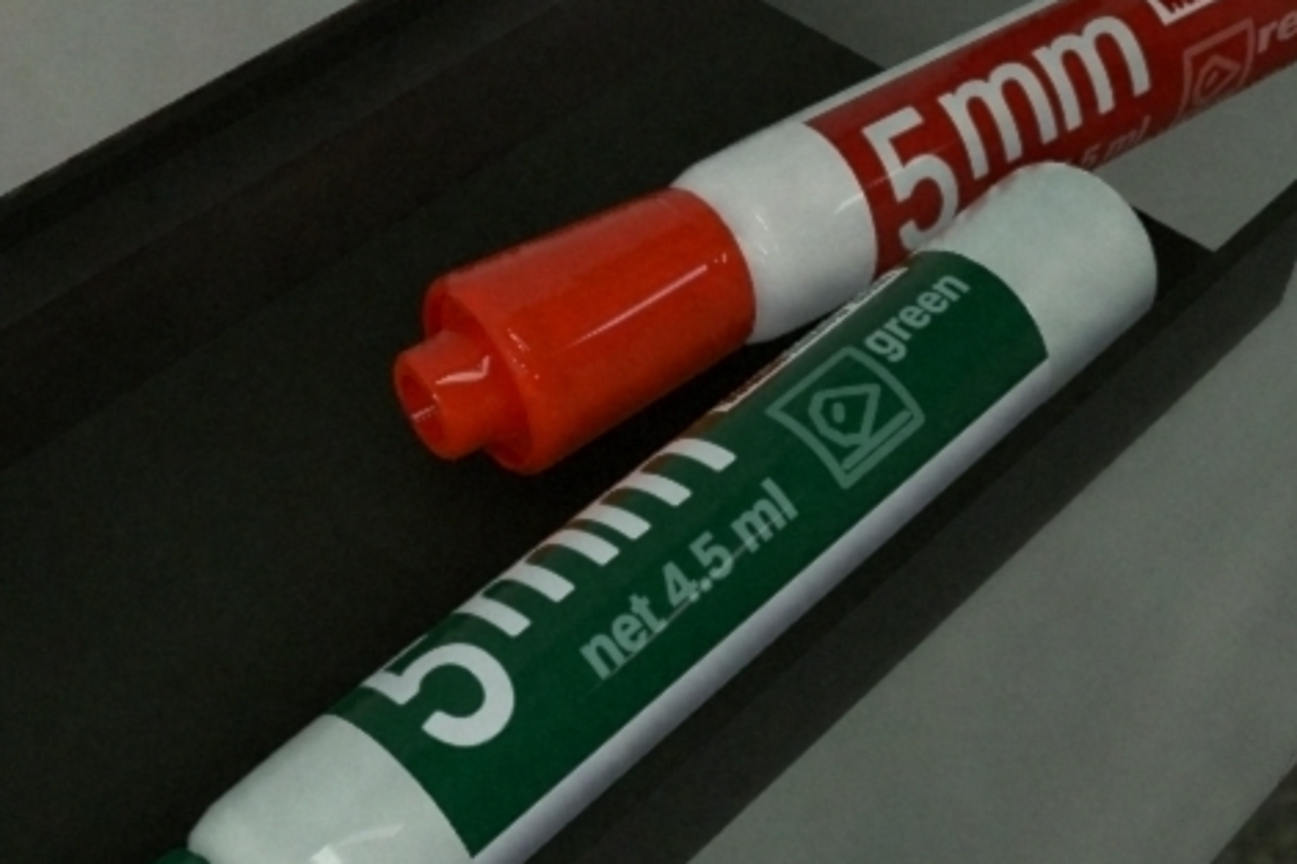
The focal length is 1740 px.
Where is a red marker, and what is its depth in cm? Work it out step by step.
Location: (1124, 51)
Edge pixels: (1035, 0), (1114, 158)
Apparent size = √((1114 - 1035)² + (158 - 0)²) = 177 px
Actual size ≈ 1.7 cm
Depth = focal length · actual size / apparent size = 1740 · 1.7 / 177 = 16.7 cm
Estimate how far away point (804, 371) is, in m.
0.137
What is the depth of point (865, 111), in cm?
15.6
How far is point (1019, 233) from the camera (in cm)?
14.7
